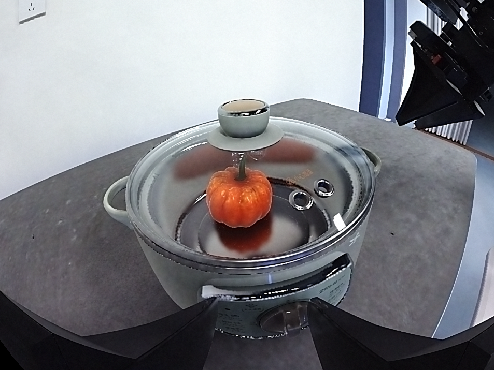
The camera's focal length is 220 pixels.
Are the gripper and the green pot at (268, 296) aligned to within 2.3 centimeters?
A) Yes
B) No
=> A
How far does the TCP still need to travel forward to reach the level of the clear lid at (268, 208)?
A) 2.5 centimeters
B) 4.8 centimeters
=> B
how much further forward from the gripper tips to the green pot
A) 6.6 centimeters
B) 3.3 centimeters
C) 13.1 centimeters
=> B
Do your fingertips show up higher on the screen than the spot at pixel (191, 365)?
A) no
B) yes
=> B
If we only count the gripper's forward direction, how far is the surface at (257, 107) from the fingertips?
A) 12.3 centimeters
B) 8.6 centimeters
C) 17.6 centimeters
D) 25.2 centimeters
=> B
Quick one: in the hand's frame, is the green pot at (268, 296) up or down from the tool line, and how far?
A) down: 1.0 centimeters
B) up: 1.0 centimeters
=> A
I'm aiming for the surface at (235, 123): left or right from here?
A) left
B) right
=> A
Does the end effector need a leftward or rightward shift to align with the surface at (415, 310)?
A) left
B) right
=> B
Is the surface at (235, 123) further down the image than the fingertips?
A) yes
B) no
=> B
